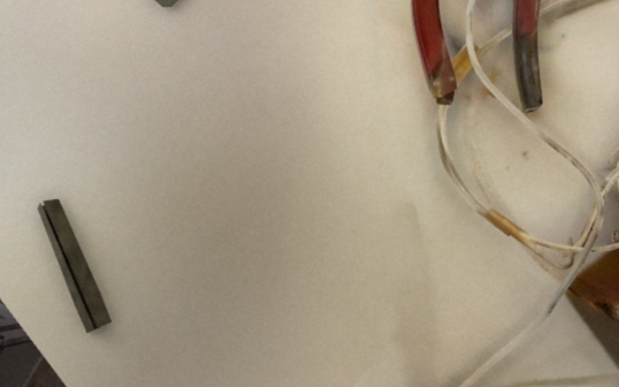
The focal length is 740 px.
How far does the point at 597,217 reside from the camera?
0.305 meters

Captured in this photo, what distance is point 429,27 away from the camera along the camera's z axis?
0.337 meters

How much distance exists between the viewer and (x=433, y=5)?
0.341 metres

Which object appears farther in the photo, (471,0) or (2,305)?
(2,305)

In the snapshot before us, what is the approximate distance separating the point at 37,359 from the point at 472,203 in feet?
1.862

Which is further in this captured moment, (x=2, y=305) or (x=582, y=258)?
(x=2, y=305)

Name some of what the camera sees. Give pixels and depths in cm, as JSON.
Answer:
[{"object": "long thin bar", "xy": [65, 255], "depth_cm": 34.6}]

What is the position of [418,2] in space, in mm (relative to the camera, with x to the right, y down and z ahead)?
(50, -88, 341)

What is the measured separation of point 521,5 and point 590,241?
11.9 centimetres

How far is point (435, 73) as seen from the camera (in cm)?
32.9

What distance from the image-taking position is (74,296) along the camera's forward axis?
1.123ft

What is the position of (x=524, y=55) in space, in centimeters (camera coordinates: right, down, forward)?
(10.1, -6.5, 34.7)

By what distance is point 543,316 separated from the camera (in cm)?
30.9

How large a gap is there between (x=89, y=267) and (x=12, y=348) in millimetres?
349

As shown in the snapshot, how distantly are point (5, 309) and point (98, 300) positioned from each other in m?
0.444

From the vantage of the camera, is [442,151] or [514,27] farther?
[514,27]

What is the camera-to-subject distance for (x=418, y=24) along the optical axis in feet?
1.111

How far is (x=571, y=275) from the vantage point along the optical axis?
301mm
